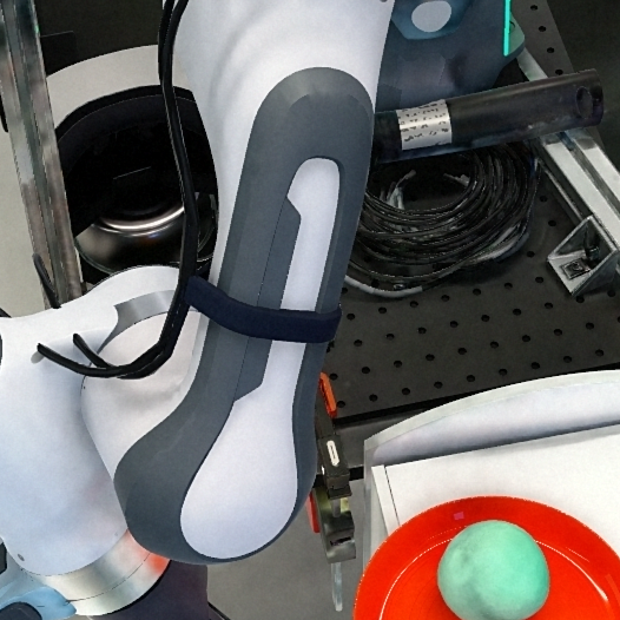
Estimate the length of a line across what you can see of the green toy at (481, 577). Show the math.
Real size ≈ 6.7 cm
Edges: (440, 591), (544, 556)
Apparent size = √((544 − 440)² + (591 − 556)²) = 110 px
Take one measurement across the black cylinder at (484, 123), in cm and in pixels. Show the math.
Real size ≈ 4.2 cm
Edges: (477, 93), (489, 145)
Apparent size = √((489 − 477)² + (145 − 93)²) = 53 px
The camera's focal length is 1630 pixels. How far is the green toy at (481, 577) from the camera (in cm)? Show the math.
Depth = focal length × real size / apparent size = 1630 × 6.7 / 110 = 99.3 cm
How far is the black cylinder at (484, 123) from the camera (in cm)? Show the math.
Depth = focal length × real size / apparent size = 1630 × 4.2 / 53 = 129.2 cm
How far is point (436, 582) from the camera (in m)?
1.050
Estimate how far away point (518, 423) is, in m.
1.096
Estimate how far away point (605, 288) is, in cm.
127.7
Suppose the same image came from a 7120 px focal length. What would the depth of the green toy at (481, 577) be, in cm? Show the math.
Depth = focal length × real size / apparent size = 7120 × 6.7 / 110 = 433.7 cm
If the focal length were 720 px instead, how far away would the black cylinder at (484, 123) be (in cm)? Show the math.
Depth = focal length × real size / apparent size = 720 × 4.2 / 53 = 57.1 cm
